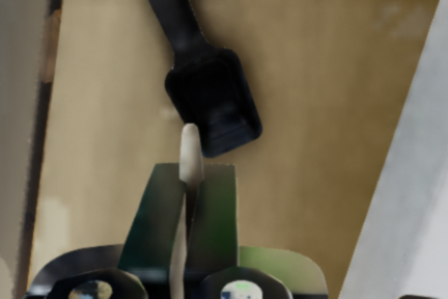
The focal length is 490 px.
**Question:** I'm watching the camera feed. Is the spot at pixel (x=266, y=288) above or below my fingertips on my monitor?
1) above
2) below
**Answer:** 2

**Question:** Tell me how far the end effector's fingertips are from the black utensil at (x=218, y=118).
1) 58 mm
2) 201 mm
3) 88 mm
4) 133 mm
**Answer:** 2

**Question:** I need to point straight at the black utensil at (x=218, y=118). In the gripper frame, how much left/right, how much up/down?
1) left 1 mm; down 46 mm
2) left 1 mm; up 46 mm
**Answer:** 1

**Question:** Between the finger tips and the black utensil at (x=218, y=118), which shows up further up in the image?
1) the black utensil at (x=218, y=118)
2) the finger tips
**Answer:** 1

